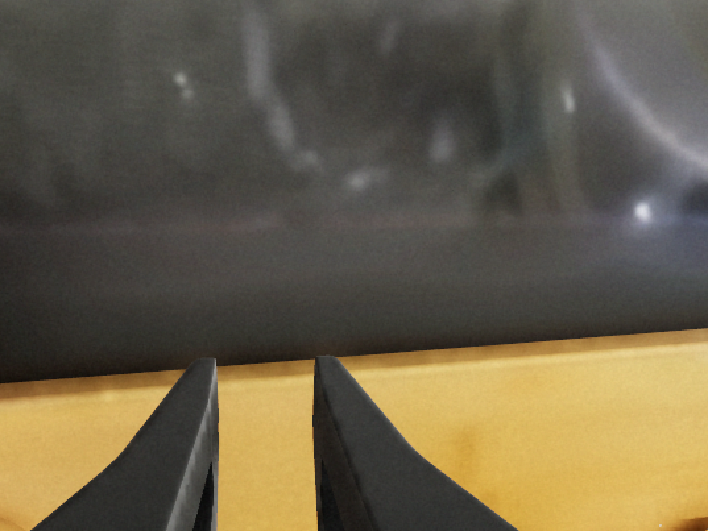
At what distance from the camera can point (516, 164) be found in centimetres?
21.1

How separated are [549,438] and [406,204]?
8.2 cm

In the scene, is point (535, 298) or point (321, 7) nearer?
point (321, 7)

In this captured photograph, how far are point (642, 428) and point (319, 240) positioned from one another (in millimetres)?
113

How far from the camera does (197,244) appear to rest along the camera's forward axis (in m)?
0.198

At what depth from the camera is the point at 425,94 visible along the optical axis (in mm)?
199

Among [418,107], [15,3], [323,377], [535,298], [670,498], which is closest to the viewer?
[323,377]

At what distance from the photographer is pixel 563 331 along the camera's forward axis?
0.233m

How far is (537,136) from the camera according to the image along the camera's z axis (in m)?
0.209

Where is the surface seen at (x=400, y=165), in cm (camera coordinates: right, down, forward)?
(1.2, -2.6, 20.4)

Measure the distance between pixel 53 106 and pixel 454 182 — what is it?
10.2 cm

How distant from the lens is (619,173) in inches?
8.61

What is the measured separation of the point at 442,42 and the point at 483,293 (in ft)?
0.228

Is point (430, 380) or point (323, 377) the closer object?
point (323, 377)

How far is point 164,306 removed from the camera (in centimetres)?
20.2

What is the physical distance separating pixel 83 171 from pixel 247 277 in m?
0.049

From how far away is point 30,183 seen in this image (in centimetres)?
18.4

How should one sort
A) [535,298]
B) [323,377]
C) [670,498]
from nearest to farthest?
1. [323,377]
2. [535,298]
3. [670,498]

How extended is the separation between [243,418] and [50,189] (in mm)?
76

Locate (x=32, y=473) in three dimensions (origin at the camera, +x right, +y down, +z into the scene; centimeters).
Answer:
(-8.2, 5.3, 19.8)

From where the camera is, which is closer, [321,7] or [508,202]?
[321,7]

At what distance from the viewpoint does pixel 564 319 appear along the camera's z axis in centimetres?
23.1

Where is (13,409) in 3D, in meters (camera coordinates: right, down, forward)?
(-0.084, 0.036, 0.191)
